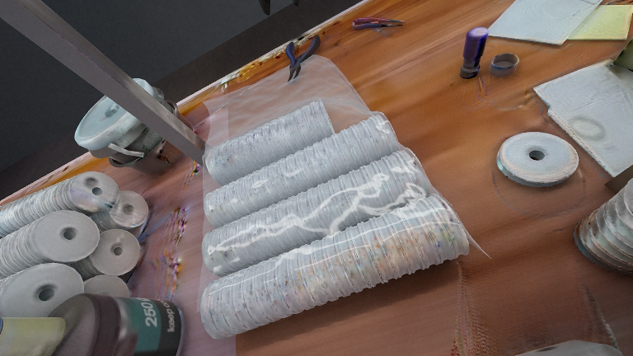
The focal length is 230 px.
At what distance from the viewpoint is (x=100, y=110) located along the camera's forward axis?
1.349 feet

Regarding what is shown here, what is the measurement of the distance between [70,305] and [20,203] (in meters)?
0.222

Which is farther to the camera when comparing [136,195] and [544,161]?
[136,195]

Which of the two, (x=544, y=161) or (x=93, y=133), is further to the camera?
(x=93, y=133)

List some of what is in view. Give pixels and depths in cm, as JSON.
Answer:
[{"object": "white ribbed cylinder", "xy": [388, 265], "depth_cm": 18.5}, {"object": "single white spool", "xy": [562, 155], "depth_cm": 21.1}]

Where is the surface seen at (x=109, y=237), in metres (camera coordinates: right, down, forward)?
(-0.289, 0.083, 0.325)

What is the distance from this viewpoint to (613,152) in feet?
0.676

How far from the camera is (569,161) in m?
0.206

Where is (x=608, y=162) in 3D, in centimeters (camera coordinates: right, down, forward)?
(25.6, -1.3, 20.4)

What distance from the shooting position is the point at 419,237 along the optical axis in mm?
182

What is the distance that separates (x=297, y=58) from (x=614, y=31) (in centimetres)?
41.7

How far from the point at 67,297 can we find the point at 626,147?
1.852 ft

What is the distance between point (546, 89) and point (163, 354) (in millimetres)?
495

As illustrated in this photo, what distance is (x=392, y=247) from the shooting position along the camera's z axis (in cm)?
18.5

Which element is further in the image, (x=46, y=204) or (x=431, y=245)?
(x=46, y=204)

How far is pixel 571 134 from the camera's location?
22.5 cm

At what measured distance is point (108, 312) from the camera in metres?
0.210

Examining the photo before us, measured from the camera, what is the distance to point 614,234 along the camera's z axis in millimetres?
150
